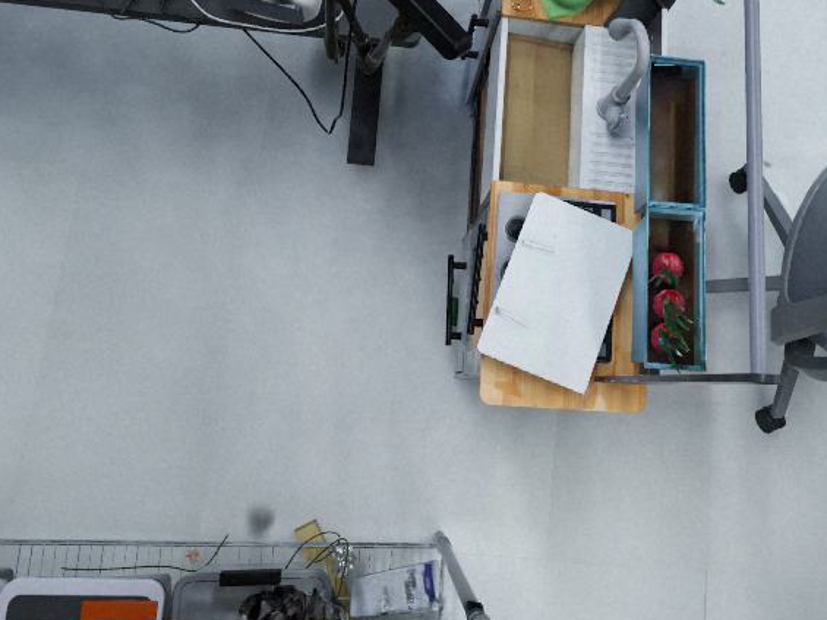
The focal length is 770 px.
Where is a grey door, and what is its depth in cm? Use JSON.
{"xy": [488, 28], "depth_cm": 161.4}
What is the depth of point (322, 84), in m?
1.969
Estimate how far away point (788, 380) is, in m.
1.882
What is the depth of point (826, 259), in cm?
141.5
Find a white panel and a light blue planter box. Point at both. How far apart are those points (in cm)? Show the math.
White panel: at (534, 299), depth ≈ 131.0 cm
Light blue planter box: at (668, 119), depth ≈ 134.9 cm
Gap in the image plane ≈ 39.1 cm
Depth gap = 134.9 - 131.0 = 3.9 cm
Straight-line distance = √(gap in the image plane² + depth gap²) = √(39.1² + 3.9²) = 39.3 cm
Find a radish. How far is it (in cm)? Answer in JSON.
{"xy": [663, 301], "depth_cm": 121.3}
